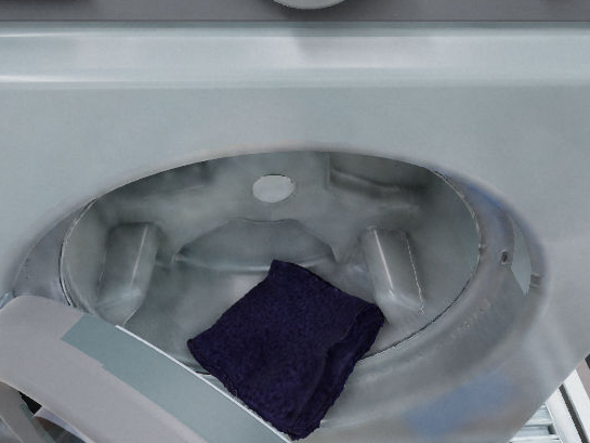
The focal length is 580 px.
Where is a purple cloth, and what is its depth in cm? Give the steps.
Pixel: (291, 344)
Opposite edges: (241, 400), (327, 281)
Size in pixels = √((327 - 241)² + (400 - 281)²) = 147 px
Real size ≈ 10.2 cm
Distance from the camera = focal length · real size / size in pixels = 580 · 10.2 / 147 = 40.2 cm
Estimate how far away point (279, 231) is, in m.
0.43
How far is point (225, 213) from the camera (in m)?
0.39
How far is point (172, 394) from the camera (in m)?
0.15
